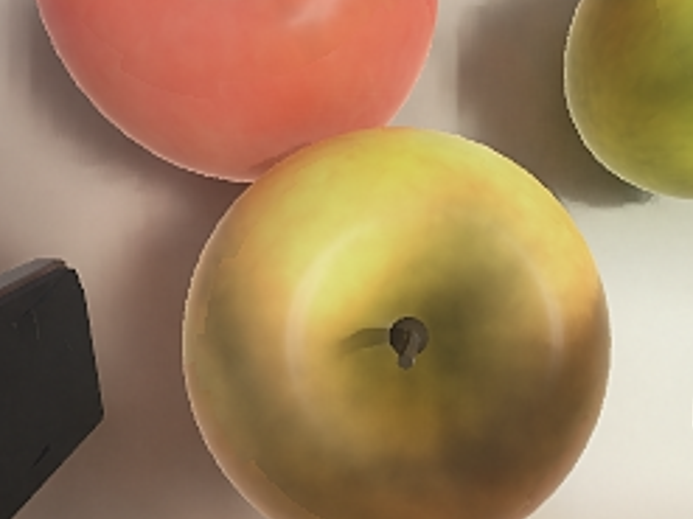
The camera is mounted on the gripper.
How much distance lies between the surface at 85,394 and the red apple near 245,49, point to point? Tell me briefly.
The distance is about 5.6 cm.
4 cm — is the red apple near 245,49 closer than that to the camera?
No.
Which one is closer to the lens, the surface at 413,203 or the surface at 481,85, in this image? Tell me briefly.
That's the surface at 413,203.
